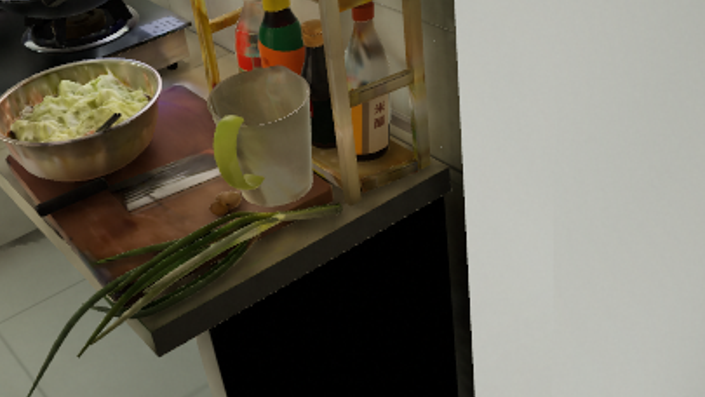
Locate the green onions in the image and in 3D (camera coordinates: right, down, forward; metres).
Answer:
(174, 267), at (-0.233, 0.090, 1.227)

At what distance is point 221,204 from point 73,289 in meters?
1.366

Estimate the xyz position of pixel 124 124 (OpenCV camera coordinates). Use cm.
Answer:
(-33.8, -11.0, 138.5)

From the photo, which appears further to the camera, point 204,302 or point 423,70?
point 423,70

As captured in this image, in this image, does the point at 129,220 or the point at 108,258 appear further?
the point at 129,220

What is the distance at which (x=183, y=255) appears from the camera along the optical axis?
1227mm

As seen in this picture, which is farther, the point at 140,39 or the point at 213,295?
the point at 140,39

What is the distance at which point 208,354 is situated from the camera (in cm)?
130.5

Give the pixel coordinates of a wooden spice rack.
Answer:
[397, 162]

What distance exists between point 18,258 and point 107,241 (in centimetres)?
151.8

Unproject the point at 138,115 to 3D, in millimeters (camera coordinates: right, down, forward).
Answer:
(-321, -124, 1402)

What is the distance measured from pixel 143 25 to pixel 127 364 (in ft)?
2.972

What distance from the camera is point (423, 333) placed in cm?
155.8

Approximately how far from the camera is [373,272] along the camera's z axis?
1.417 metres

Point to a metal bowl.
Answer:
[112,155]

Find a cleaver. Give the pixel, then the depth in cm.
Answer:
[127, 195], 139.7 cm

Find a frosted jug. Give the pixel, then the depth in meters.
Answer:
(242, 145), 1.255 meters

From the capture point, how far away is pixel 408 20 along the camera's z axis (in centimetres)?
128.3

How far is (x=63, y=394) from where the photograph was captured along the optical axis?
221.1cm

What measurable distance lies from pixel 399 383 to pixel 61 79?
30.10 inches

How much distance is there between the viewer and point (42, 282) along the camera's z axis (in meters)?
2.582

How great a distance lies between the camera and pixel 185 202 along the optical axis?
4.490 ft
